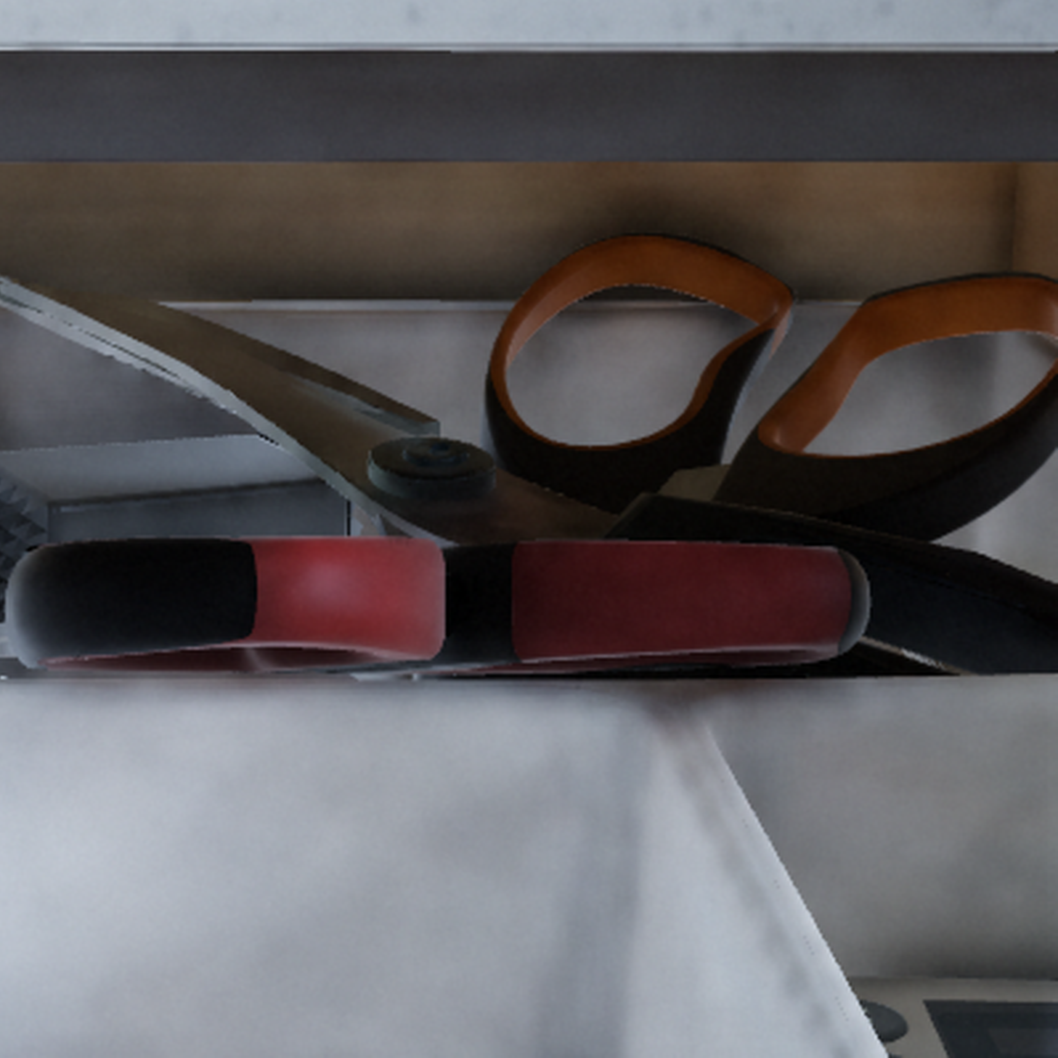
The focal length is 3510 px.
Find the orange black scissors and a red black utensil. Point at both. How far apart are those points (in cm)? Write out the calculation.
Orange black scissors: at (966, 481), depth ≈ 49.7 cm
Red black utensil: at (820, 603), depth ≈ 36.3 cm
Difference in the image plane ≈ 4.6 cm
Depth difference = 49.7 − 36.3 = 13.4 cm
Total distance = √(difference in the image plane² + depth difference²) = √(4.6² + 13.4²) = 14.2 cm
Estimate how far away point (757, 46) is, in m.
0.341
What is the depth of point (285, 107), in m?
0.382
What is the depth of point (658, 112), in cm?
38.3
